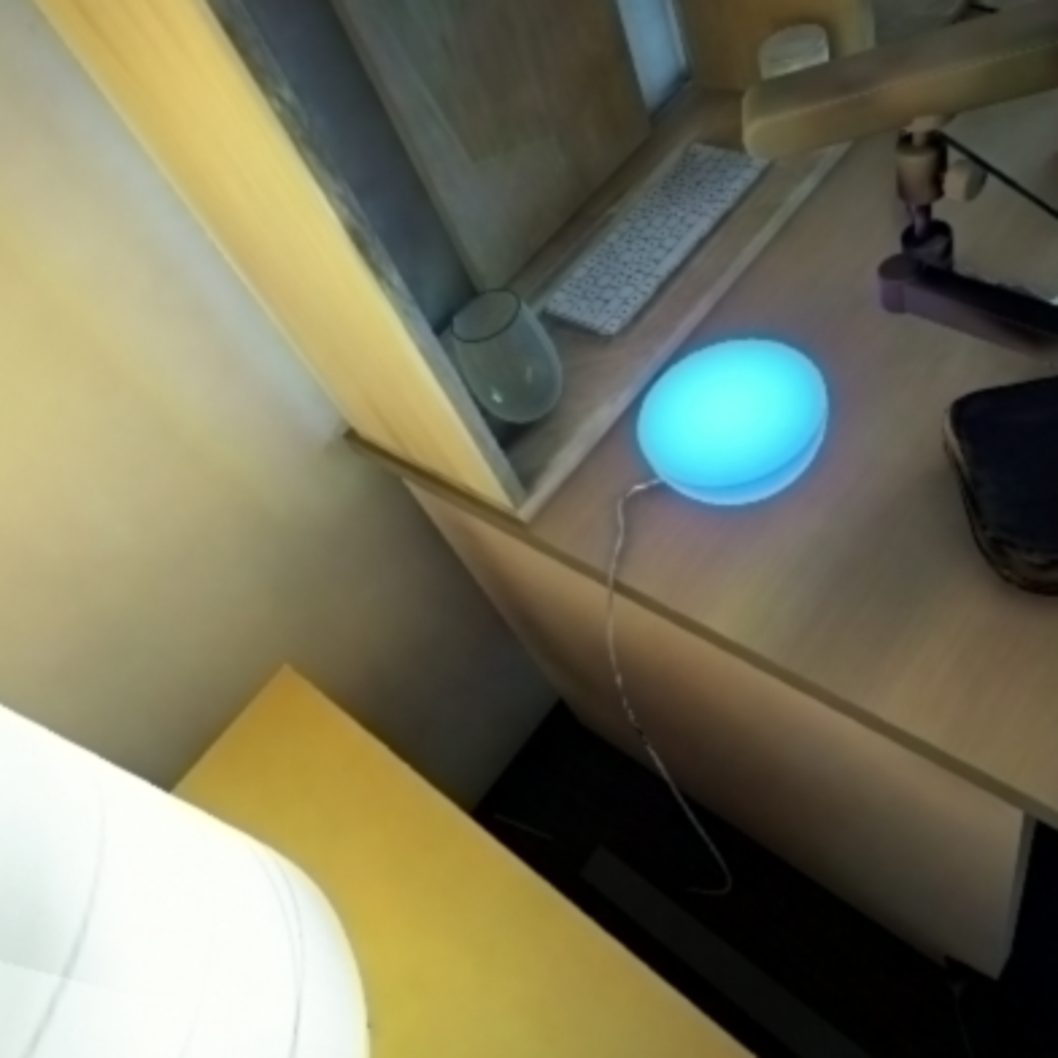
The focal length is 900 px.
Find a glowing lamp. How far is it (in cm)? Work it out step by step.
Location: (719, 414)
Edge pixels: (669, 485), (801, 353)
Span in the image = √((801 − 669)² + (485 − 353)²) = 187 px
True span ≈ 14.4 cm
Distance = focal length × true span / span in the image = 900 × 14.4 / 187 = 69.3 cm
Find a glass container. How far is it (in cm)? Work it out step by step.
Location: (511, 341)
Edge pixels: (475, 294), (537, 418)
Span in the image = √((537 − 475)² + (418 − 294)²) = 139 px
True span ≈ 12.2 cm
Distance = focal length × true span / span in the image = 900 × 12.2 / 139 = 79.0 cm
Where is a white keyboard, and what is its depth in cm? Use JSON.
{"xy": [624, 271], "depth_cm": 91.3}
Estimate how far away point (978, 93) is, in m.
0.437
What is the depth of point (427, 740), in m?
1.256
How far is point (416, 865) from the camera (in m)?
0.673
